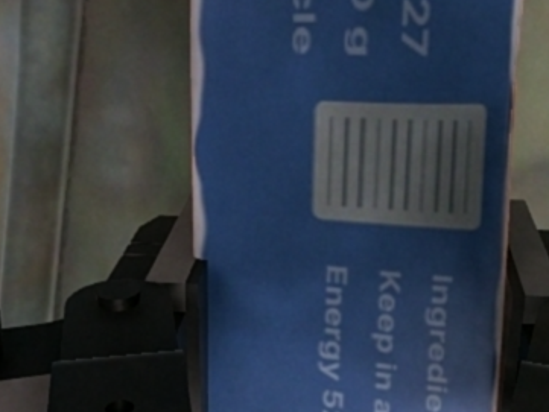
> For this photo, is the spot at 522,192 or the spot at 230,285 closer to the camera?
the spot at 230,285
> For this photo, is the spot at 57,309 or the spot at 251,405 closer to the camera?
the spot at 251,405
> Tell me the distance between the camera and the spot at 268,37.
about 4.7 inches
